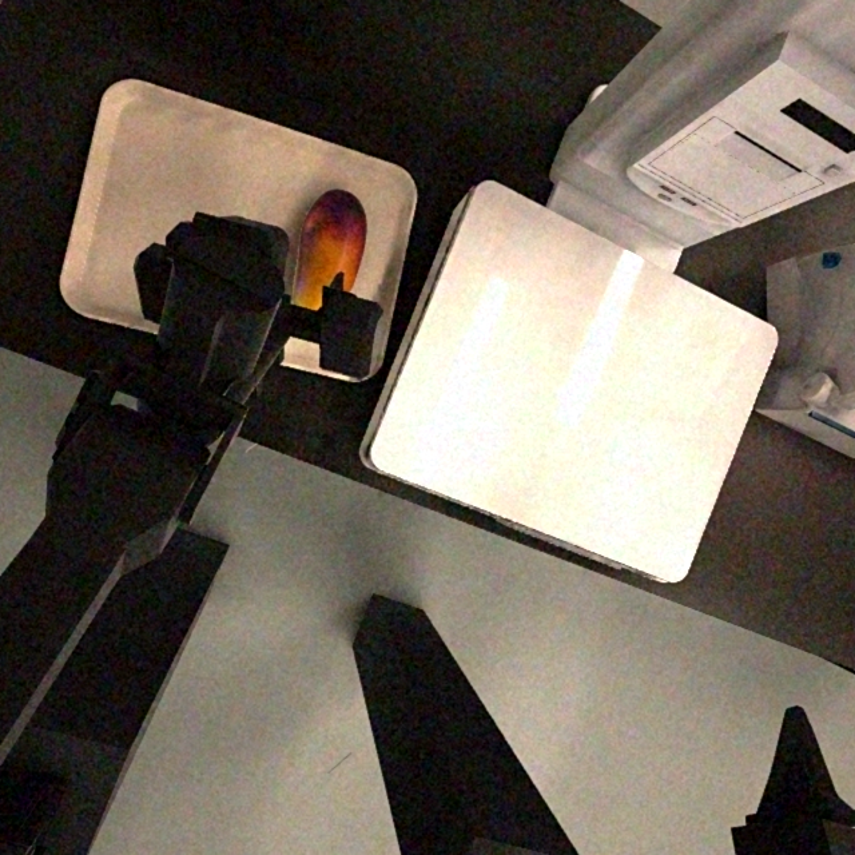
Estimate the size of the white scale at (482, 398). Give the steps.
Physical size ~ 30.2 cm
Opposite edges: (515, 530), (626, 249)
Size in pixels = sqrt((626 - 515)**2 + (530 - 249)**2) = 302 px
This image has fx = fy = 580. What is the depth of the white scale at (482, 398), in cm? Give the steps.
Depth = focal length * physical size / size in pixels = 580 * 30.2 / 302 = 58.0 cm
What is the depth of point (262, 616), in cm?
139.6
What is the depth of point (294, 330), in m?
0.439
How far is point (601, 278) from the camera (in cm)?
58.0
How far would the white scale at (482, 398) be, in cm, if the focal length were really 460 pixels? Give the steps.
Depth = focal length * physical size / size in pixels = 460 * 30.2 / 302 = 46.0 cm
